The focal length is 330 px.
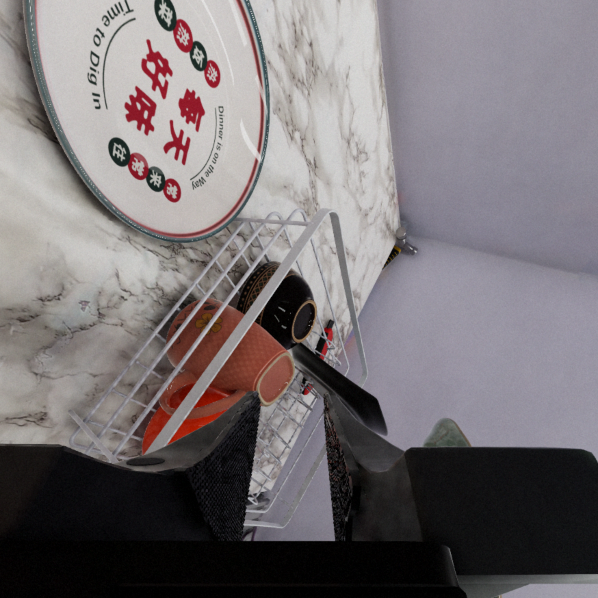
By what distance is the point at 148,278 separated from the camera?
0.311 meters

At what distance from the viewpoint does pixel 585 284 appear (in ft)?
2.357

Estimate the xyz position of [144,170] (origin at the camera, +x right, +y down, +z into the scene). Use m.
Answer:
(-0.118, -0.090, 0.282)

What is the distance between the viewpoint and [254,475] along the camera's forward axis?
602 millimetres

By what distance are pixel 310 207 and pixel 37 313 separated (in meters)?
0.356

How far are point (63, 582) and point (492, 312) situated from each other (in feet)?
2.854

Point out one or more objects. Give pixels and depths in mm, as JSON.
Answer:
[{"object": "white wire dish rack", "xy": [267, 293], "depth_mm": 270}, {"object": "round plate", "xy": [189, 57], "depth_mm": 293}]

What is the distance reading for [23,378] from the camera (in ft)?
0.797

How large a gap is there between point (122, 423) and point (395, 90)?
631mm

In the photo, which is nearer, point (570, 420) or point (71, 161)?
point (71, 161)

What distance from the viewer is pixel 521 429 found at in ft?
2.055

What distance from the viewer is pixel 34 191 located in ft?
0.755

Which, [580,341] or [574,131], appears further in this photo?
[580,341]

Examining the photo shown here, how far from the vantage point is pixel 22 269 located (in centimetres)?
23.2

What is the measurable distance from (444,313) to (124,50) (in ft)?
2.435

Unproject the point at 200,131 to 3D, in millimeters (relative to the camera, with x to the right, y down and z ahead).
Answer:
(-83, -132, 316)

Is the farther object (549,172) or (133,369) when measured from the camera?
(549,172)

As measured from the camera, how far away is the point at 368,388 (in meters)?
0.775
